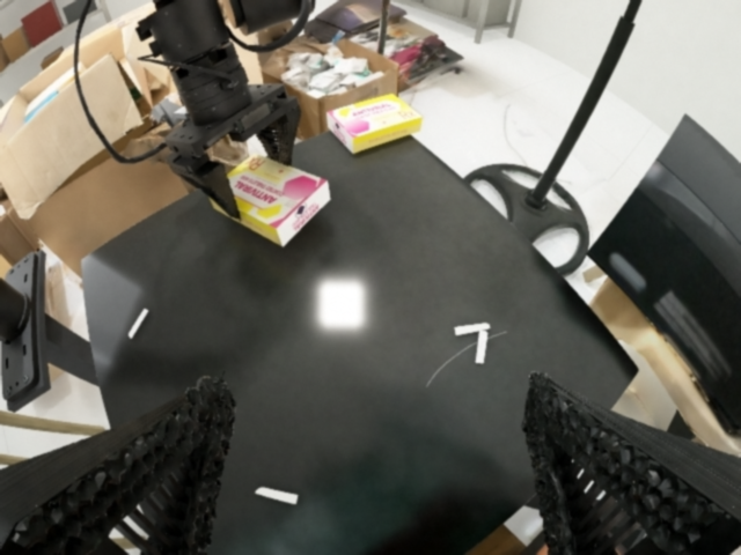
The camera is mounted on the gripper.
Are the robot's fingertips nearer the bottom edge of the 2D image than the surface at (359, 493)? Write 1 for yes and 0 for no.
0
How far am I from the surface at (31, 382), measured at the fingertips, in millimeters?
386 millimetres
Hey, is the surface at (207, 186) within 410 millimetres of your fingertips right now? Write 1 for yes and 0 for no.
1
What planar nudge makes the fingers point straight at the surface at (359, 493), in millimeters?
11 millimetres left / 168 millimetres down
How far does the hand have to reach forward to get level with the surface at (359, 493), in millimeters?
62 millimetres
